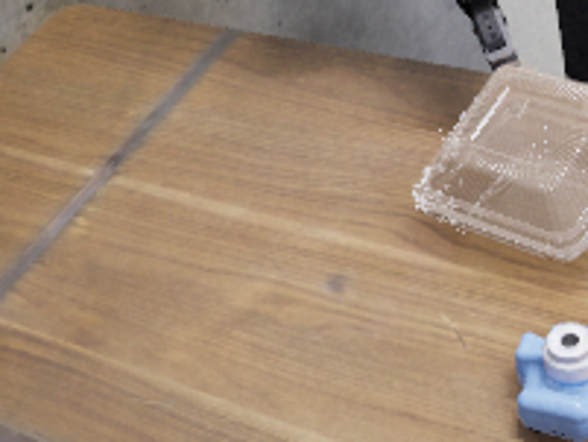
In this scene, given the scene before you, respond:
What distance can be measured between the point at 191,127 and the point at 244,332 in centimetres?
26.6

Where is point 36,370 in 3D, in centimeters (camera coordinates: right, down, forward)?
(-19.6, 11.3, 105.2)

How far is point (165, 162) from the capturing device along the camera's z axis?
120.4cm

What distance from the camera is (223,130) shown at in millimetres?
1218

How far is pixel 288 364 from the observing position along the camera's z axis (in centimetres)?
99.6

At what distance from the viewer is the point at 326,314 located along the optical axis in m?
1.02

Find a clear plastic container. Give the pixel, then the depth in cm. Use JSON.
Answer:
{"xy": [557, 168], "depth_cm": 96.0}

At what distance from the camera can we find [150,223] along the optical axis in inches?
45.18

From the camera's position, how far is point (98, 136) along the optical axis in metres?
1.26

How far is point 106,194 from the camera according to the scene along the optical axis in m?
1.19

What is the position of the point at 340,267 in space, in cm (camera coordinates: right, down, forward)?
(3.5, 3.5, 105.6)

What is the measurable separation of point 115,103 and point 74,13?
18.4cm

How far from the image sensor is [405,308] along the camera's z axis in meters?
1.01

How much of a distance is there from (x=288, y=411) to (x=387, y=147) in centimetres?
27.7
